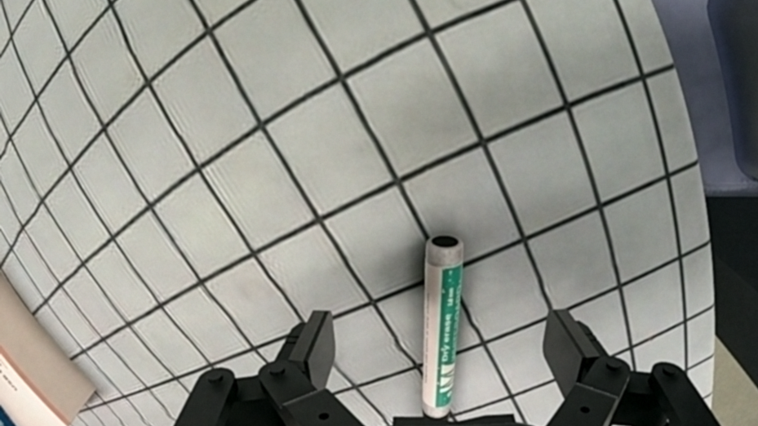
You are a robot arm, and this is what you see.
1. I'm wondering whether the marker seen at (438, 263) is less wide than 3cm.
yes
